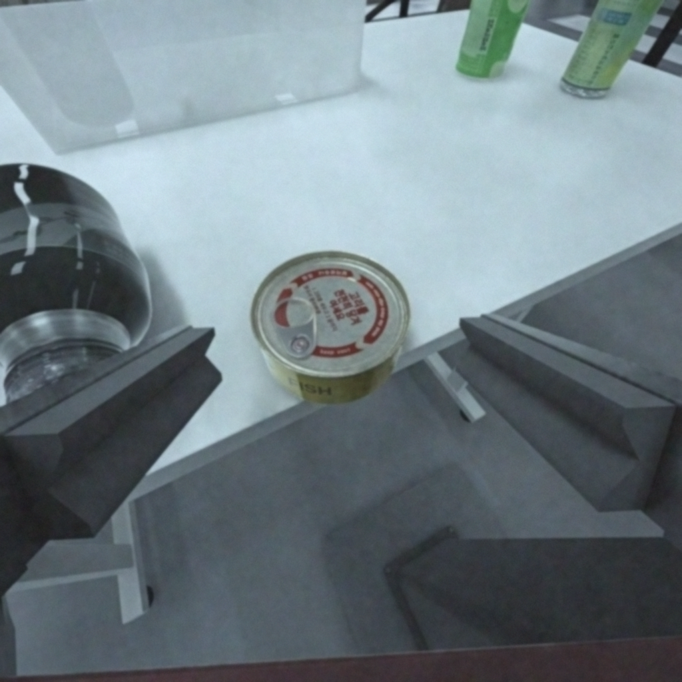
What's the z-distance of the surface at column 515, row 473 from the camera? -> 87.6 cm.
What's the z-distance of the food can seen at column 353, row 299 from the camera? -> 15.2 cm.
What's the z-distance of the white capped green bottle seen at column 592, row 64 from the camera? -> 33.9 cm.
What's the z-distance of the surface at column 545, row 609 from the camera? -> 24.1 cm.
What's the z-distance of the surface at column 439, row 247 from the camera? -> 21.7 cm.
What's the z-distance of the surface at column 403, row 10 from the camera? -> 130.1 cm.
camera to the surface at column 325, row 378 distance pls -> 12.5 cm.
